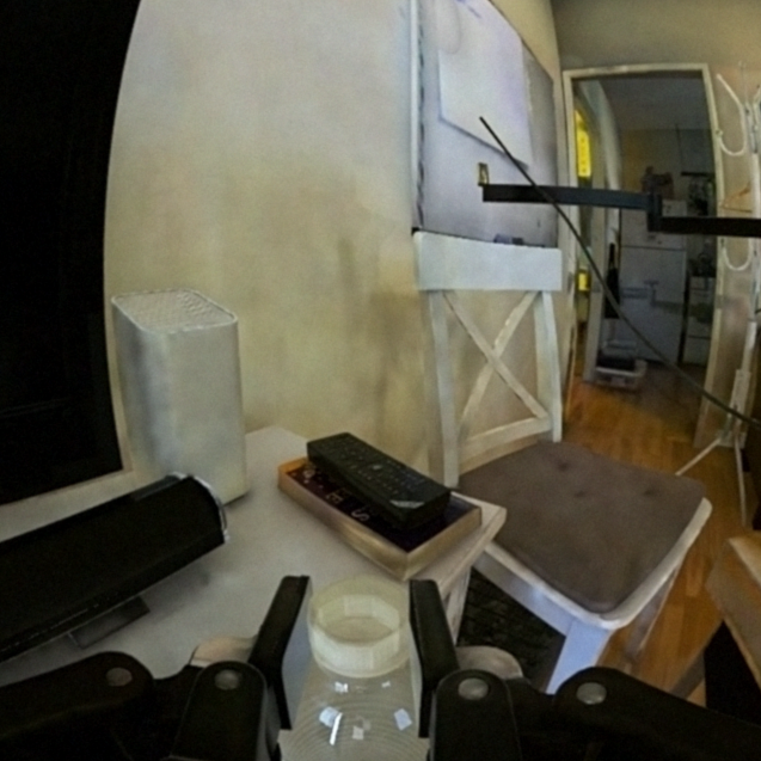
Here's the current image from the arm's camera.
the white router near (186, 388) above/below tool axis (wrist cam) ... 3.3 cm up.
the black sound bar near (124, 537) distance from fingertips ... 21.6 cm.
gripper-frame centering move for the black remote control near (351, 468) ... 1.8 cm to the left and 4.2 cm down.
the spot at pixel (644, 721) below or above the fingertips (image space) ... Below.
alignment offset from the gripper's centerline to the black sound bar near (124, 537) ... 16.3 cm to the left and 6.0 cm down.
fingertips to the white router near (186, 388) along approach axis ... 23.6 cm.
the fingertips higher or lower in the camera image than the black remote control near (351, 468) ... Lower.
